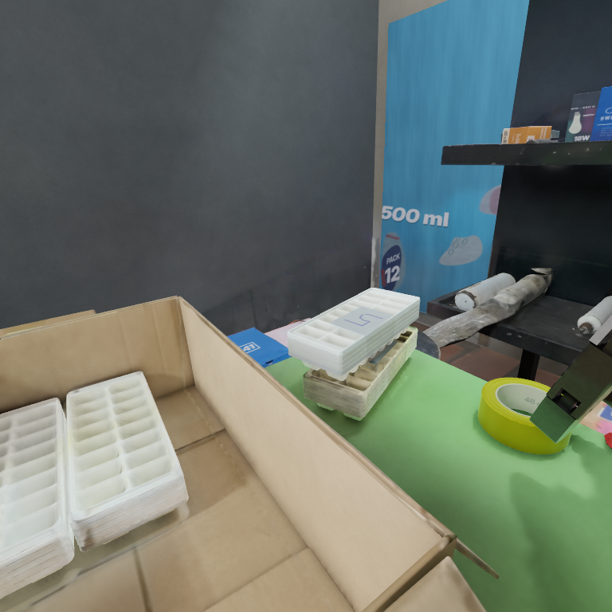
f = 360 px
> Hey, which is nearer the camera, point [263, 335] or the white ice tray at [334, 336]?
the white ice tray at [334, 336]
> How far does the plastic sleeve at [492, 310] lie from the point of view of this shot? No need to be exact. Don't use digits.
ninety-five centimetres
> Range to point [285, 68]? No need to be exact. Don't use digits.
one hundred eighty-five centimetres
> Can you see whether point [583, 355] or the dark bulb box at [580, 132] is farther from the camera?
the dark bulb box at [580, 132]
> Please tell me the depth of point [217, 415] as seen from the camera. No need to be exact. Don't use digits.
fifty-five centimetres
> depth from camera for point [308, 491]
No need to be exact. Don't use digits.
thirty-three centimetres
